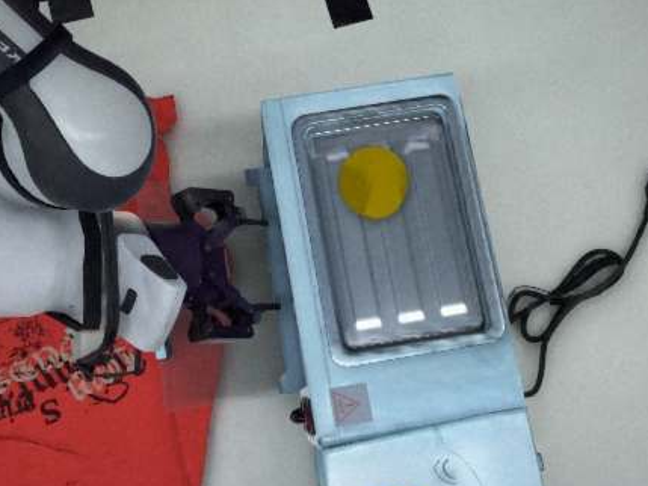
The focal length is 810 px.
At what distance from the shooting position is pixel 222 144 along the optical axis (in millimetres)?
939

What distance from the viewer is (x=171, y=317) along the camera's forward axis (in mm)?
614

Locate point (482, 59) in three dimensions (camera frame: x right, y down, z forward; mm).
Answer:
(190, -220, 984)

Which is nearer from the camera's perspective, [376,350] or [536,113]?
[376,350]

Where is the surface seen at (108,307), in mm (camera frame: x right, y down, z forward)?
(-160, 48, 589)

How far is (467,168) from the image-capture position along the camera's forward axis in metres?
0.731

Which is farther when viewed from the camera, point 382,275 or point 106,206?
point 382,275

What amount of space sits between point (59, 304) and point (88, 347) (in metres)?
0.110

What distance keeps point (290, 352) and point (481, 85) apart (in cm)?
39.7

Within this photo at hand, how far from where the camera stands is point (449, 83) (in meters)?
0.752

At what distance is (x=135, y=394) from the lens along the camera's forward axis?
34.11 inches

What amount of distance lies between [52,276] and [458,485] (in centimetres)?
36.7

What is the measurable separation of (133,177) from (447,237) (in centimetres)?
31.0

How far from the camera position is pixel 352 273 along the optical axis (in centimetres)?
71.6

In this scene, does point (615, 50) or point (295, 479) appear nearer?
point (295, 479)

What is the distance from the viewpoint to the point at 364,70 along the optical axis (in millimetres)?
971

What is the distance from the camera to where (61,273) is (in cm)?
58.3
